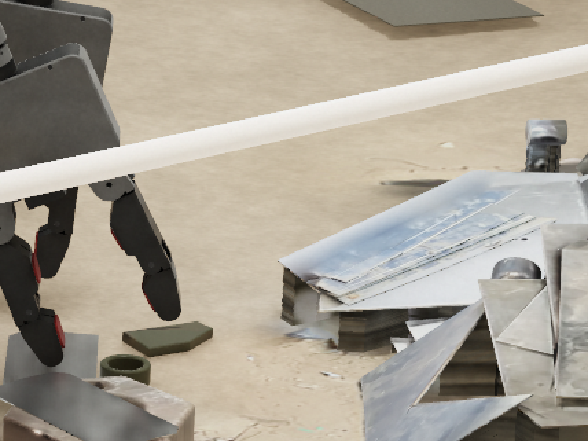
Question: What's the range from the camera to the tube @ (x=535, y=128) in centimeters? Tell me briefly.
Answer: Maybe 418 centimetres.

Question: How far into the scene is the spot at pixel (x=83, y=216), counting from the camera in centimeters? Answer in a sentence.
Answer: That's 434 centimetres.

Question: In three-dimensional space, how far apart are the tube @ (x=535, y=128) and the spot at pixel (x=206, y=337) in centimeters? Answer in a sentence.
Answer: The distance is about 49 centimetres.

